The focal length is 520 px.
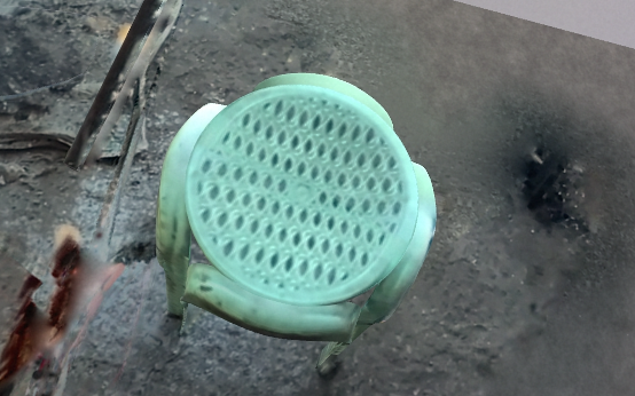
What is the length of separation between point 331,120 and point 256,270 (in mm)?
207

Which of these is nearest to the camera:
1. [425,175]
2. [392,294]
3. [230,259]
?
[230,259]

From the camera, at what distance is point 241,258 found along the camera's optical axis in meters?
0.56

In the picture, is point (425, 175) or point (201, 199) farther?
point (425, 175)

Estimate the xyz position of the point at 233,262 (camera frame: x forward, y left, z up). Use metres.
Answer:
(0.551, 0.089, -0.068)

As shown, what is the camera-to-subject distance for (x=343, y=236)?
59.4cm

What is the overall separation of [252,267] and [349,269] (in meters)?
0.10

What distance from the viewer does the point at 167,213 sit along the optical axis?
580 millimetres

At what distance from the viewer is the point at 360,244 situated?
1.935 ft

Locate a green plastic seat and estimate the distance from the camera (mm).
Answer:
(283, 183), 608 mm

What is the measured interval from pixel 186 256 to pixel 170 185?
8.5cm

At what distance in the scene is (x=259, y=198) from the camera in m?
0.59

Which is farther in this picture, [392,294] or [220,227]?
[392,294]

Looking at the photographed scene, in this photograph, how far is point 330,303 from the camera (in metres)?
0.56

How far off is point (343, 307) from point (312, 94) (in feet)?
0.84

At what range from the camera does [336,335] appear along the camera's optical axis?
584 millimetres

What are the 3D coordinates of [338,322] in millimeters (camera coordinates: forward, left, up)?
(573, -23, -137)

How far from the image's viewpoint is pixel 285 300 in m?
0.55
